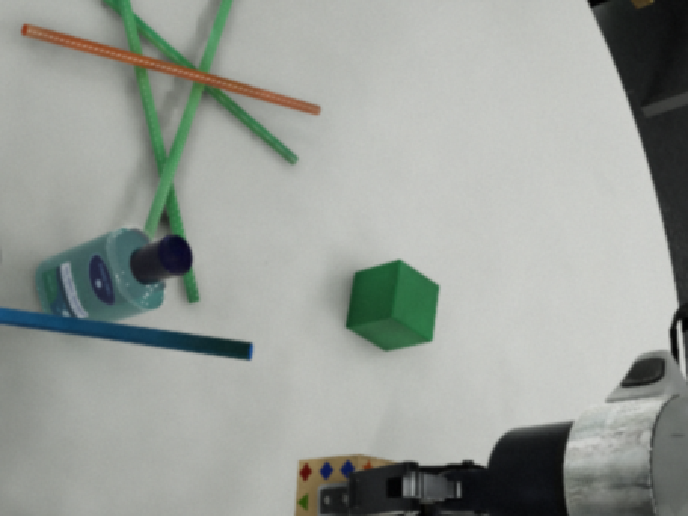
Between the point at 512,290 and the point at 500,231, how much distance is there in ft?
0.19

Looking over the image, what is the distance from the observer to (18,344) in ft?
2.00

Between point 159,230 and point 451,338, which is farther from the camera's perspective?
point 451,338

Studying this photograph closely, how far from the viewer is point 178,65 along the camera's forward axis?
0.72 metres

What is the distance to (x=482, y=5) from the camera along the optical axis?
1076 mm

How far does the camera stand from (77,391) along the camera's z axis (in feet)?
2.07

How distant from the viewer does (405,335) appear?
811 millimetres

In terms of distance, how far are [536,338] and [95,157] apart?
0.50 meters

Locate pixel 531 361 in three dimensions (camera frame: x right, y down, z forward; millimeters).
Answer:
(178, 98, 999)

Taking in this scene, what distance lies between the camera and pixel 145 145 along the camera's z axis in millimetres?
712

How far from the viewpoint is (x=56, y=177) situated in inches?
25.73

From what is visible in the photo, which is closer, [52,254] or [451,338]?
[52,254]

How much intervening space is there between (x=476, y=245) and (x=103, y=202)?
40.7 centimetres

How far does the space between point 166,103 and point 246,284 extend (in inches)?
5.49

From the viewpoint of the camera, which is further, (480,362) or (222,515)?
(480,362)

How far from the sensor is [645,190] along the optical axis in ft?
4.12

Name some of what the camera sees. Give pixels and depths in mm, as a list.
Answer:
- orange stick [124,58]: 688 mm
- green stick [151,227]: 672 mm
- green cube [393,310]: 788 mm

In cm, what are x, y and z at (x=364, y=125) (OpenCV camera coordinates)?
(1.7, -11.2, 89.1)
